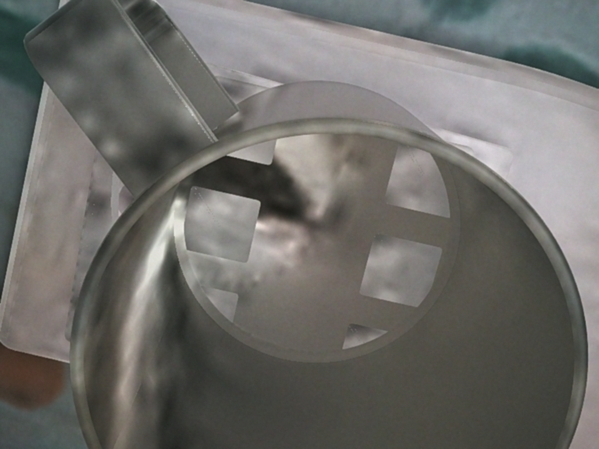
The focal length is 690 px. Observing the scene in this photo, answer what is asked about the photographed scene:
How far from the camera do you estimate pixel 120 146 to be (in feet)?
0.27

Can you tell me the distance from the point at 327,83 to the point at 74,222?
0.238ft

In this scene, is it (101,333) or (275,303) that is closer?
(101,333)

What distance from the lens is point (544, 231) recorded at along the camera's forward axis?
0.08 meters

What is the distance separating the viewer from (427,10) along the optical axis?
0.17 meters

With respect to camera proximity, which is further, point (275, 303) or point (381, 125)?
point (275, 303)

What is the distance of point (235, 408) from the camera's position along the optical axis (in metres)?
0.14

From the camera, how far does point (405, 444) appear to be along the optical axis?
12.4 cm

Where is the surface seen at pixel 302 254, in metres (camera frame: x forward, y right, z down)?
(0.168, 0.001, 0.007)

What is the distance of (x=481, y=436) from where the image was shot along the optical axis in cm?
10.9

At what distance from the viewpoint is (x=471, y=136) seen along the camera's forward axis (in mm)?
165

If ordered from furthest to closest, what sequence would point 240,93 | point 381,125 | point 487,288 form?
1. point 240,93
2. point 487,288
3. point 381,125

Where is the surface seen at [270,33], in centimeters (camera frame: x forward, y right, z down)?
(16.0, -0.7, -4.5)

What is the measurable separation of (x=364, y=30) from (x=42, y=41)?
0.10 metres

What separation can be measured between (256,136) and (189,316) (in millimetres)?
86

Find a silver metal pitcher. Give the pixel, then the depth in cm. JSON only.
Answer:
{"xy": [500, 267], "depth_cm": 12.5}

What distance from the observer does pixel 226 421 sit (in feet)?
0.43

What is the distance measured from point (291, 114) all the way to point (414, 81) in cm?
7.6
